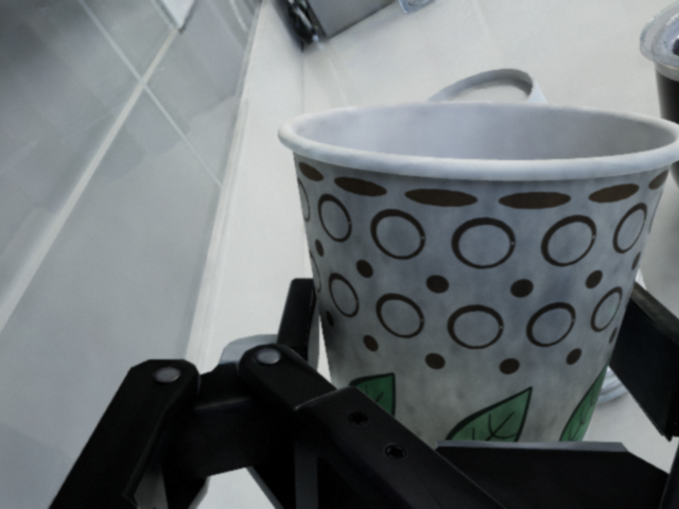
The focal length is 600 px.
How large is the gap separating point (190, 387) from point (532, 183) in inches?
2.74

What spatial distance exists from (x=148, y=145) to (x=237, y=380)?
31.7cm

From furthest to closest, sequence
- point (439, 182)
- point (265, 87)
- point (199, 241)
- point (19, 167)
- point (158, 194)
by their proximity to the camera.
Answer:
point (265, 87) → point (199, 241) → point (158, 194) → point (19, 167) → point (439, 182)

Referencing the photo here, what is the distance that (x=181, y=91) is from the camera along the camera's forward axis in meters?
0.496

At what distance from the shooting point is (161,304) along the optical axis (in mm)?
333

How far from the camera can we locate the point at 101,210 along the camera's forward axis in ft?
1.045

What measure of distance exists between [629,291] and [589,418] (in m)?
0.033

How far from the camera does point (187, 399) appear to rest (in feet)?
0.348

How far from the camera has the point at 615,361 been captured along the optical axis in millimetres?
151

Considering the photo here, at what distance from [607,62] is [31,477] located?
1.784 ft

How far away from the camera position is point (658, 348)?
0.435 ft

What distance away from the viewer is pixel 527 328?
11.5cm

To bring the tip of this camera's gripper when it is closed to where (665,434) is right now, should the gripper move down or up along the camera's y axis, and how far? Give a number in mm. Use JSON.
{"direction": "down", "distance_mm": 26}

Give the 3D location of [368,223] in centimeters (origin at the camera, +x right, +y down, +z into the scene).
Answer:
(0.6, -0.6, 11.4)

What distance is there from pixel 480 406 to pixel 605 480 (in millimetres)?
35

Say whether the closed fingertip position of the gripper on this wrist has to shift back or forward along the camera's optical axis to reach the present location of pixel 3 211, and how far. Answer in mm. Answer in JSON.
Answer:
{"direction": "forward", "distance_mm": 82}

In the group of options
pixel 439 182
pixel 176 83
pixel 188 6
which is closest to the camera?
pixel 439 182

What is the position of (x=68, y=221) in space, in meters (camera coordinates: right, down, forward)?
(-0.132, -0.016, 0.290)

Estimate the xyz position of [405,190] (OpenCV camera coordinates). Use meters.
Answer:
(0.012, -0.011, 0.107)

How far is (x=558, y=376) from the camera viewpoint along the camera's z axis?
0.123 metres

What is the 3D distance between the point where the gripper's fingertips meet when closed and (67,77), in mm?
281

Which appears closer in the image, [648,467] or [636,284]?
[648,467]

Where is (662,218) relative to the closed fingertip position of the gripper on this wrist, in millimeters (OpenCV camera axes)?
(171, -35, 209)

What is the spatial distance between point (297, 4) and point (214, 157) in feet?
2.000

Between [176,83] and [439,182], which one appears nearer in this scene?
[439,182]

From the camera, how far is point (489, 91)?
0.269 meters

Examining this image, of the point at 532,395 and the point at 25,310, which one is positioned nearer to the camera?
the point at 532,395
